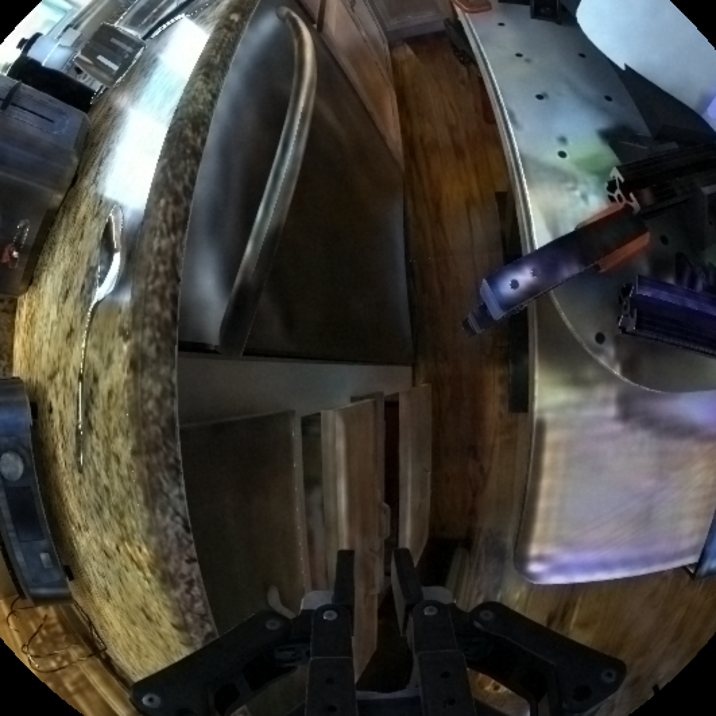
| the brown cabinet door near <383, 111> depth value (millimetres) | 746 |
| depth reading for the spot at <556, 351> (millimetres) | 134 |
| d(the spot at <622, 173>, the spot at <286, 483>) (millimetres) | 346 |
